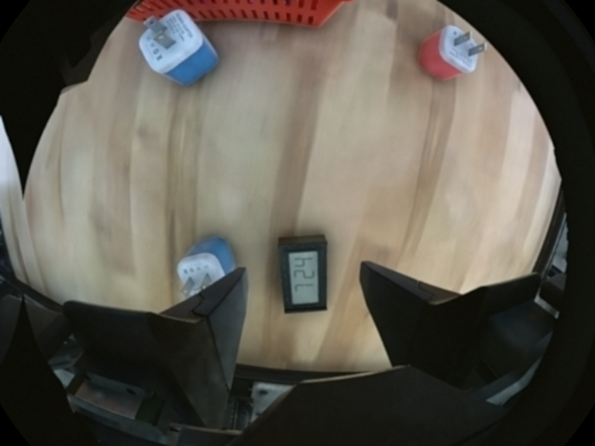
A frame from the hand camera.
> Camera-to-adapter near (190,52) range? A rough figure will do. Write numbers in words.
Nine centimetres.
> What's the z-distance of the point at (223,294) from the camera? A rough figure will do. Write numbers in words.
Eight centimetres.
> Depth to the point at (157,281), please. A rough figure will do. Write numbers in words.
Eighteen centimetres.
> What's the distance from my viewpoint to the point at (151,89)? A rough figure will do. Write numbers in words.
Thirteen centimetres.
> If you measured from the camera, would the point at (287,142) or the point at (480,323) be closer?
The point at (480,323).
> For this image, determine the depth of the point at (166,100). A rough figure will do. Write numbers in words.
Thirteen centimetres.
